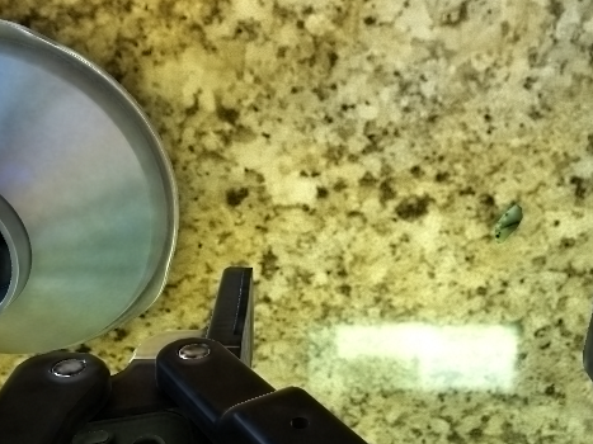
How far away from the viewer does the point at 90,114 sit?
10.36 inches

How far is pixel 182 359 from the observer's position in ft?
0.366

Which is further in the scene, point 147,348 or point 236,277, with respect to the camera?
point 236,277

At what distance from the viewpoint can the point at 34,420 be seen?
96mm

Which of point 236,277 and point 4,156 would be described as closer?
point 236,277

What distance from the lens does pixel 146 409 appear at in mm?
109

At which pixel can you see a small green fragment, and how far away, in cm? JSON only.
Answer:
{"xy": [500, 231], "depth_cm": 31.6}

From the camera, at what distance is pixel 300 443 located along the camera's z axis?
3.37 inches

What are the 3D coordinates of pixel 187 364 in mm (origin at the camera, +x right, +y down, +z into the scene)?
(-17, 22, 110)

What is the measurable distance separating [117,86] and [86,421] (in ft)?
0.635

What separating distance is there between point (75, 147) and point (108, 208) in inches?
0.97

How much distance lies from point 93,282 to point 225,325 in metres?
0.159

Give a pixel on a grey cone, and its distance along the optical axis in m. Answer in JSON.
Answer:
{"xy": [70, 225], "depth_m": 0.257}

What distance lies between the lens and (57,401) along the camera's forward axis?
0.100 metres

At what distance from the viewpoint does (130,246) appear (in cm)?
27.6

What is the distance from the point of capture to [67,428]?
0.319 ft

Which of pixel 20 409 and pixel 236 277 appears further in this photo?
pixel 236 277

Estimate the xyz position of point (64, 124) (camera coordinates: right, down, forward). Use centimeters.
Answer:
(-8.2, -3.4, 25.8)

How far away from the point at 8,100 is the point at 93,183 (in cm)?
3.9
